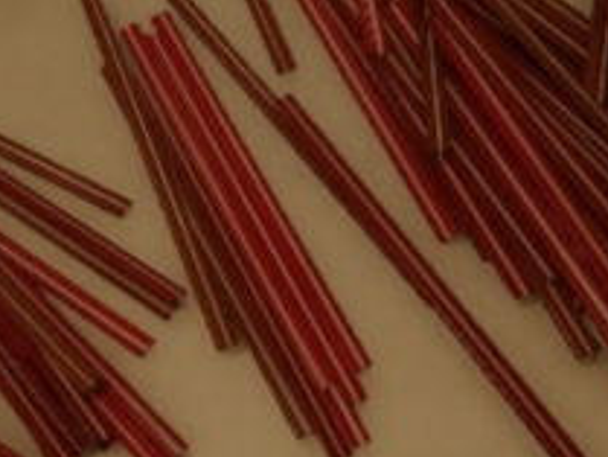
From the viewpoint of this photo, pixel [280, 114] is 0.25m away.
Pixel [132, 126] lies at roughly 0.26m from the camera.
Pixel [373, 103] is at a depth of 0.25m.
The real-world distance between pixel [280, 114] and pixel [341, 417] is approximately 0.09m.
